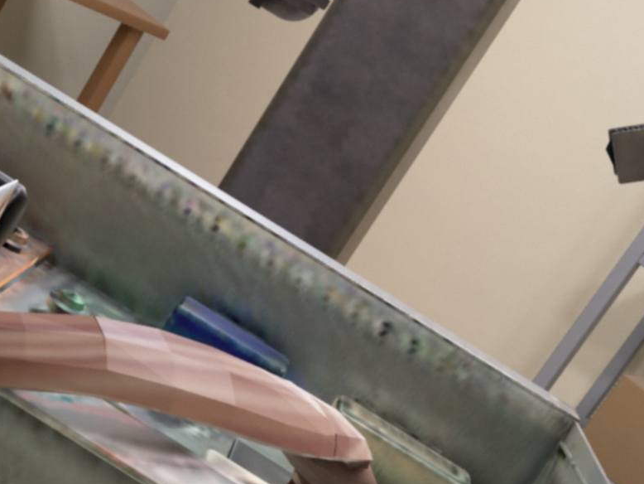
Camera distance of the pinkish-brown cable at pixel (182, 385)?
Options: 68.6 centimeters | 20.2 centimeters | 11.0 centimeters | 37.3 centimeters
11.0 centimeters

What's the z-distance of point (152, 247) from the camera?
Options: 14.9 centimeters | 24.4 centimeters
24.4 centimeters

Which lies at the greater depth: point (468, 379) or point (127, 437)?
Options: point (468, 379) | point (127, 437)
point (468, 379)

